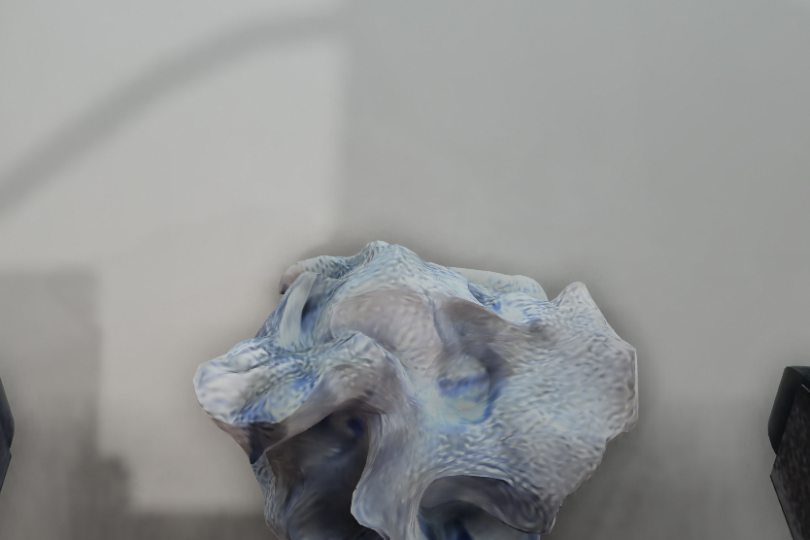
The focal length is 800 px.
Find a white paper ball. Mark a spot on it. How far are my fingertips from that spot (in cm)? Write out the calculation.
Where the fingertips would meet: at (390, 419), depth ~ 8.5 cm
White paper ball: at (393, 435), depth ~ 7.0 cm
Forward = object depth - fingertip depth = 7.0 - 8.5 = -1.5 cm
Right of the fingertips ~ 0.0 cm
Down from the fingertips ~ -0.2 cm
Straight-line distance = sqrt(forward**2 + right**2 + down**2) = sqrt((-1.5)**2 + 0.0**2 + (-0.2)**2) = 1.5 cm
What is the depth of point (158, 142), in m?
0.099
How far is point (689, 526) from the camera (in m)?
0.098
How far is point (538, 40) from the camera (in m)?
0.098
